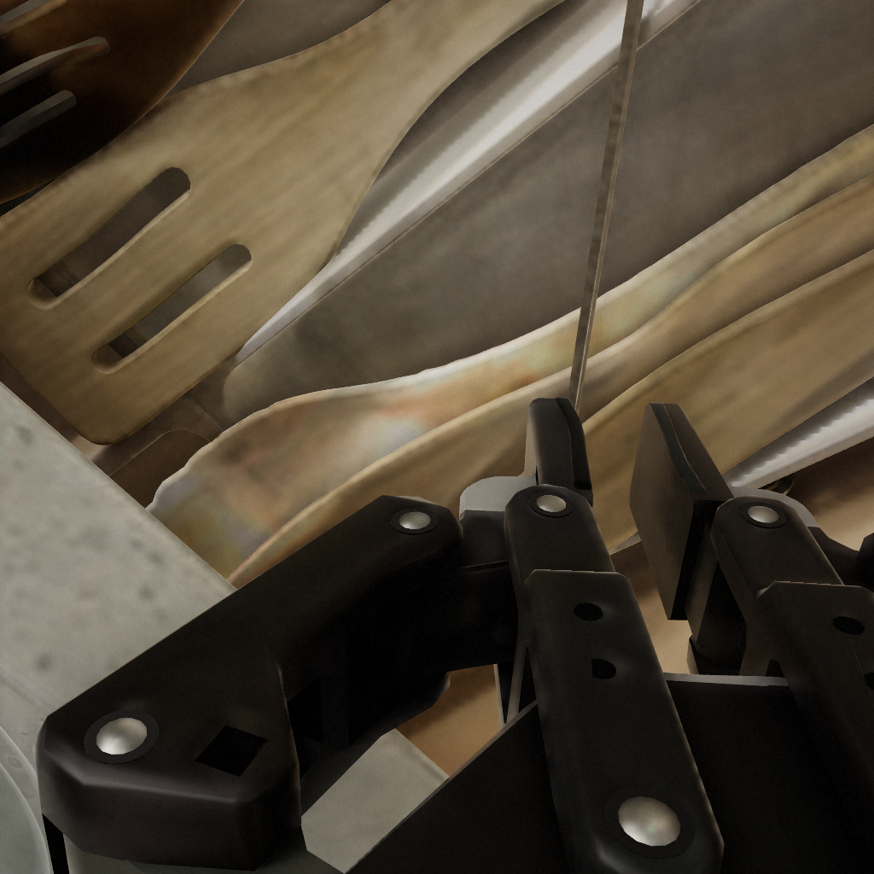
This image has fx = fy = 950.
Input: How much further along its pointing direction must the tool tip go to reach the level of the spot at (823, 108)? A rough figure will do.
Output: 0.07 m.
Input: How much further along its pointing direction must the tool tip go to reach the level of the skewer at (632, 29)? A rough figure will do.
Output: 0.03 m.
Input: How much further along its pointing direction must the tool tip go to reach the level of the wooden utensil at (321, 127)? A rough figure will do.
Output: 0.06 m.
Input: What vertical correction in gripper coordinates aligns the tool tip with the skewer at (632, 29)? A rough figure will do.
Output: Up by 0.07 m.
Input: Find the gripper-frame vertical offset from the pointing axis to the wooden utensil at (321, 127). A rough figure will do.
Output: Up by 0.05 m.
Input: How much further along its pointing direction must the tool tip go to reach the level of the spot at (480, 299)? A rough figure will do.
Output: 0.10 m.
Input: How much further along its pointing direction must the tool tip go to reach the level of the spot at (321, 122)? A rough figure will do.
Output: 0.06 m.
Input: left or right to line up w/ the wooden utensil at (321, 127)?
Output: Left.
